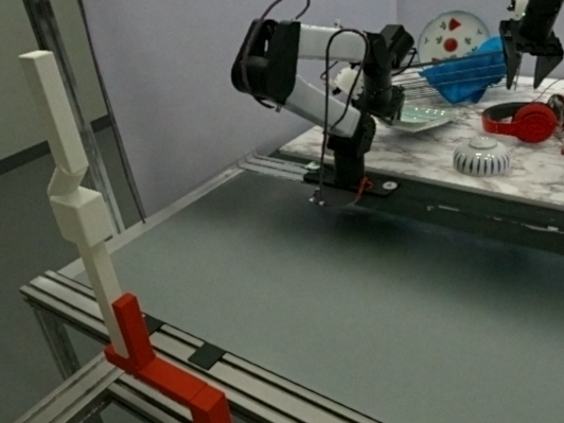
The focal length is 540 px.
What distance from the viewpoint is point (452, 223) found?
935 millimetres

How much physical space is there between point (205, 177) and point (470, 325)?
66.5 cm

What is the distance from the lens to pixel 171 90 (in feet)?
3.507

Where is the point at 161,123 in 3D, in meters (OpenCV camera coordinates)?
(-0.237, -0.174, 1.065)

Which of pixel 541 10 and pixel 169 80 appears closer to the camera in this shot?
pixel 541 10

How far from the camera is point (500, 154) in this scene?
1.063 metres

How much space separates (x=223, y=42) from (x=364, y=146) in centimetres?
38.7

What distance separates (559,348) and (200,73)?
2.695 feet

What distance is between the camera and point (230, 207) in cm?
108.1

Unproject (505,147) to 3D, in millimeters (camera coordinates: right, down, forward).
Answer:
(450, -128, 1083)

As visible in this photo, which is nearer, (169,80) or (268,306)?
(268,306)

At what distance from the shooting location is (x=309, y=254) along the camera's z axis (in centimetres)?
90.4

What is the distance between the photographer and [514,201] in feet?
3.284

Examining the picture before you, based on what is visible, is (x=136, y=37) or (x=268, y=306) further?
(x=136, y=37)

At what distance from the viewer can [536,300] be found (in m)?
0.743

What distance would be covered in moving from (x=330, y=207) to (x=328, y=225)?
0.214 feet

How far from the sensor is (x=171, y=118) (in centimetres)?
108.1
